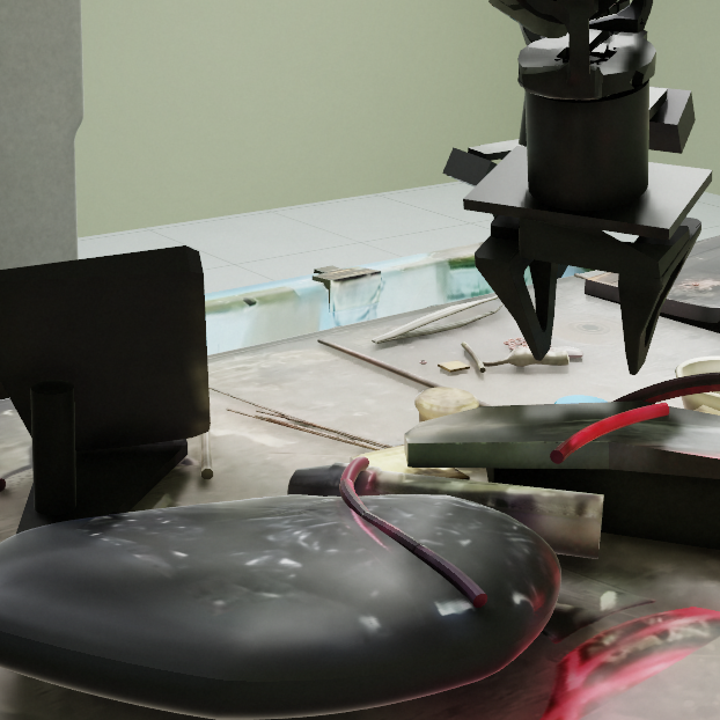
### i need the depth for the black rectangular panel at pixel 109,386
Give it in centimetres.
63.2 centimetres

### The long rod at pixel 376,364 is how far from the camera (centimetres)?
82.3 centimetres

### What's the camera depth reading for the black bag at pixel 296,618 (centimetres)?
46.2 centimetres

